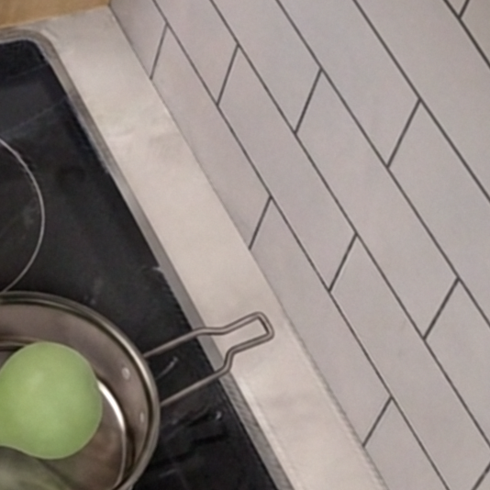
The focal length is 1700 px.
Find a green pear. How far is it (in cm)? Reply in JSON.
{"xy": [45, 382], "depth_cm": 59.4}
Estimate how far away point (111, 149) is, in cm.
73.0
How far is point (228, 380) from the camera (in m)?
0.66
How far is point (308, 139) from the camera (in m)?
0.64
